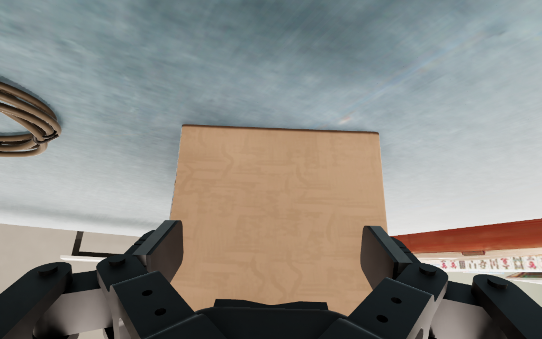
Distance the end effector must still advance to draw even with the spot at <352, 204>? Spell it out.
thirty millimetres
vertical distance from gripper axis to the spot at <352, 204> (tool frame)? Spell it out.
seven millimetres up
how far the spot at <223, 139> from gripper fingers
Spell it out.
seventy-one millimetres
How far apart sideways are the gripper tips and the spot at <373, 224>, and in what direction? Spell it out.
fifty-eight millimetres right
